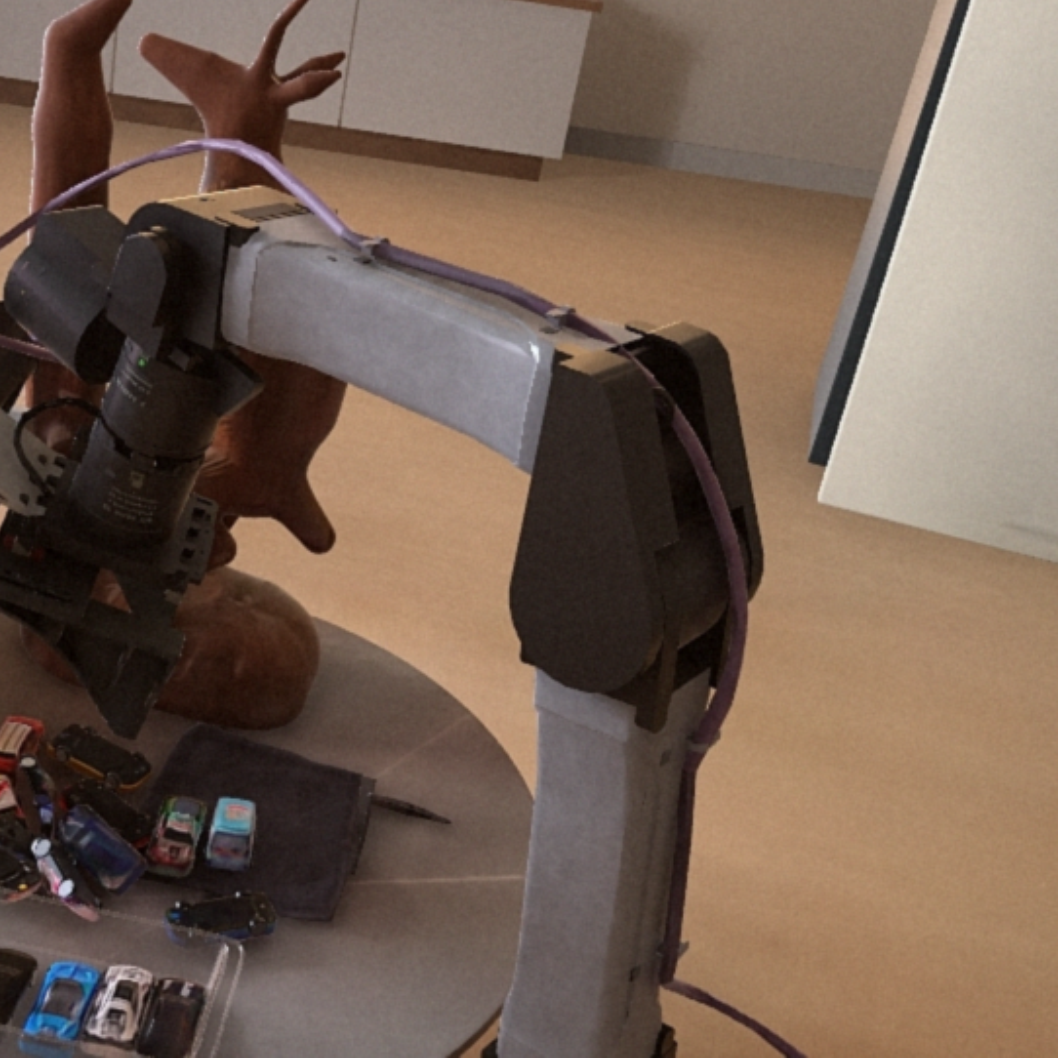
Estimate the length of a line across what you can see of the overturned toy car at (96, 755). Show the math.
Physical size: about 7.1 cm
Endpoints: (55, 734), (144, 781)
Size in the image = sqrt((144 - 55)^2 + (781 - 734)^2) = 101 px
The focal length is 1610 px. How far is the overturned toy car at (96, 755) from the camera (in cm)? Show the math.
Depth = focal length * physical size / size in the image = 1610 * 7.1 / 101 = 113.2 cm
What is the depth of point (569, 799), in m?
0.656
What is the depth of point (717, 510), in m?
0.620
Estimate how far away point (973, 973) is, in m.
1.658
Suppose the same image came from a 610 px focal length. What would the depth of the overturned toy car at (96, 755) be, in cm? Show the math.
Depth = focal length * physical size / size in the image = 610 * 7.1 / 101 = 42.9 cm
